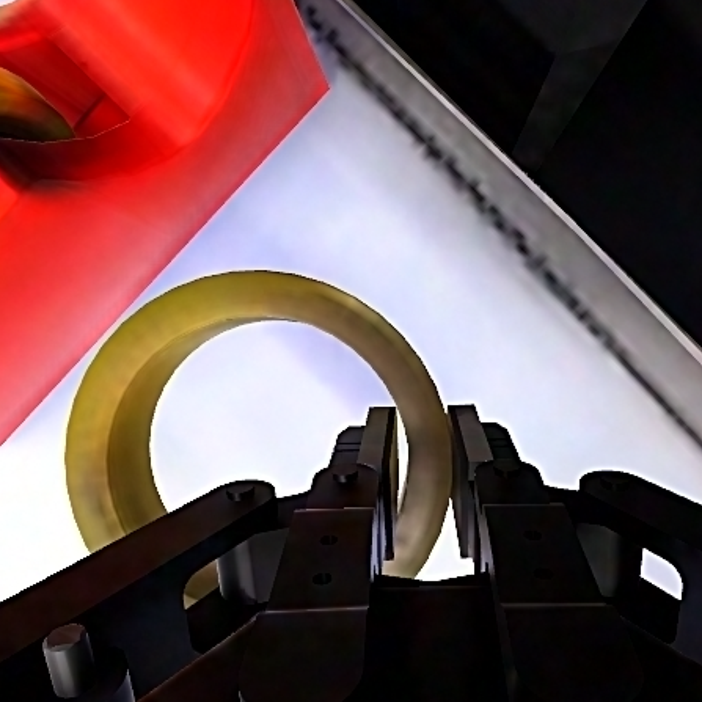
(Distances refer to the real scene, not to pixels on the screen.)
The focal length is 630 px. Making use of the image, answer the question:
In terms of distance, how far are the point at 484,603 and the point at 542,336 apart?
0.586ft

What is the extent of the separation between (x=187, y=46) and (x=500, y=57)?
311mm

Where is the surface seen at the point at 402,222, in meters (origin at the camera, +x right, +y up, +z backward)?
(0.023, 0.047, -0.250)

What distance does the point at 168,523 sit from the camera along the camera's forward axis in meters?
0.104

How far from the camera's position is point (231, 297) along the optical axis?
0.149 metres

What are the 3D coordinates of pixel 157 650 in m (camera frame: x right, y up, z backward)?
(-0.028, -0.045, -0.093)

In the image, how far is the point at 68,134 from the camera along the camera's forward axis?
210 millimetres

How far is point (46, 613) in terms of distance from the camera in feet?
0.273

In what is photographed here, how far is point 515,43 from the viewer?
1.360 ft

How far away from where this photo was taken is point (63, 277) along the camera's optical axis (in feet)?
0.697

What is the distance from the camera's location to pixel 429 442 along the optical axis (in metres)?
0.144

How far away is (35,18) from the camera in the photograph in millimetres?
211

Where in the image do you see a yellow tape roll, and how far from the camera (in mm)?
[107, 449], 151 mm
